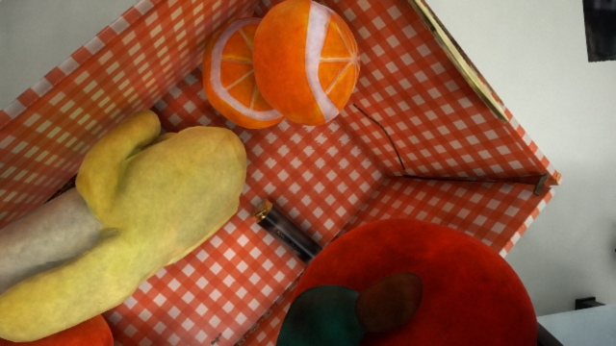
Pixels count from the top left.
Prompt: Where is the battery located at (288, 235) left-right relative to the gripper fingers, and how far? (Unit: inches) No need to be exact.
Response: 2in to the left

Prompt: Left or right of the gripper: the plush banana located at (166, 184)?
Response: left

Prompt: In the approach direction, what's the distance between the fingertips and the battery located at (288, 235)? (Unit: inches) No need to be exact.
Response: about 4in

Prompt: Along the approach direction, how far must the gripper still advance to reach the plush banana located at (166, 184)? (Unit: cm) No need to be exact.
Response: about 4cm

